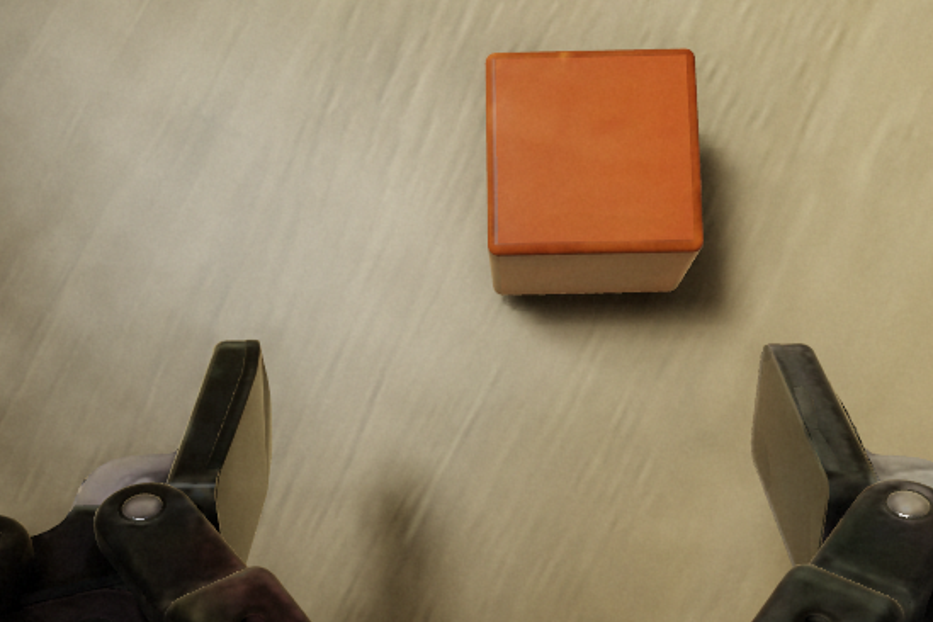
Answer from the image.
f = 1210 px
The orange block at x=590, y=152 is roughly 39 millimeters across.
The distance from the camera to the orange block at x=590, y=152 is 221 millimeters.
